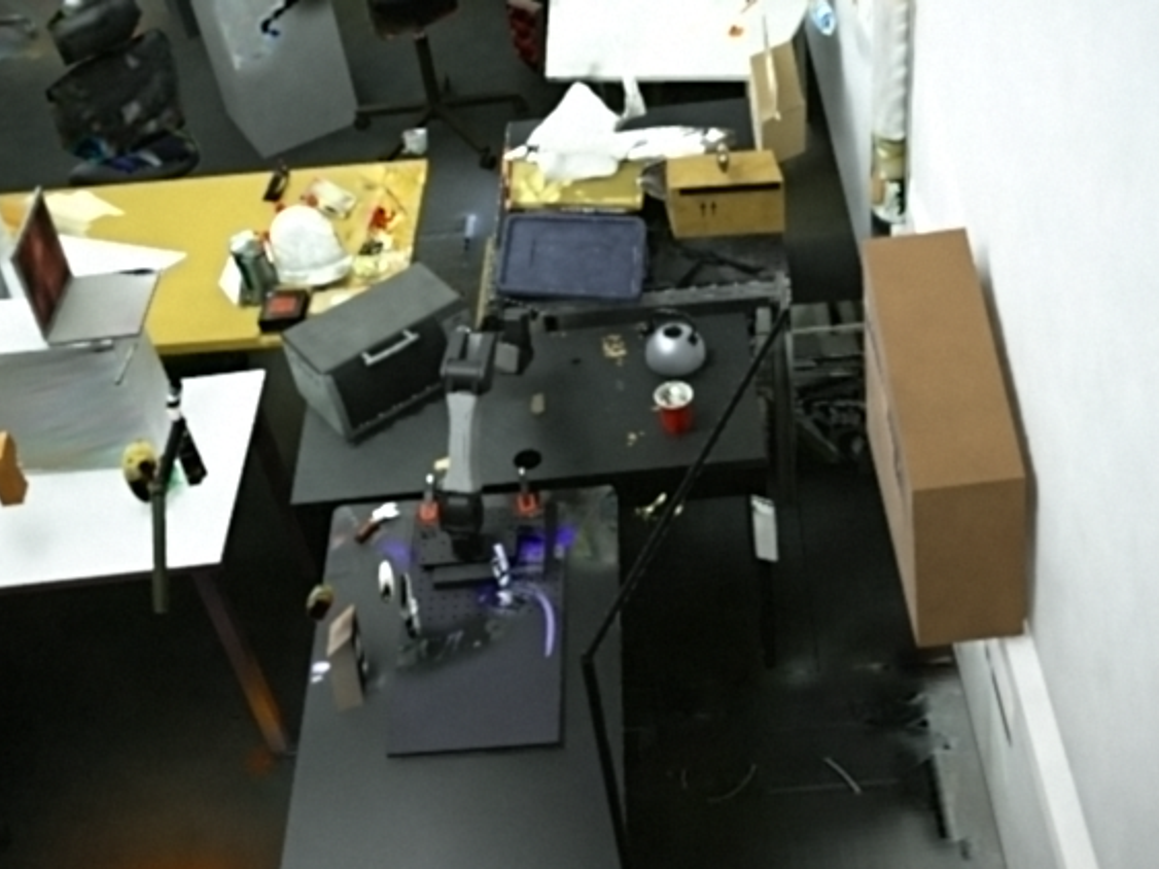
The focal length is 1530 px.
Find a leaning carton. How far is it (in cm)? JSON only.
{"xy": [923, 303], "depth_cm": 289.0}
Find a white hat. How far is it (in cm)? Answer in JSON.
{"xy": [297, 237], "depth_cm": 383.2}
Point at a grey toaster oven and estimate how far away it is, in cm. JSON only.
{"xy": [388, 320], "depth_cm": 346.3}
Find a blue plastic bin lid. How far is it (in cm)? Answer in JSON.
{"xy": [587, 250], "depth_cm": 371.5}
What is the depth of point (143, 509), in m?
3.451
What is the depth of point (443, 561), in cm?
312.1
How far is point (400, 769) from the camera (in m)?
2.844
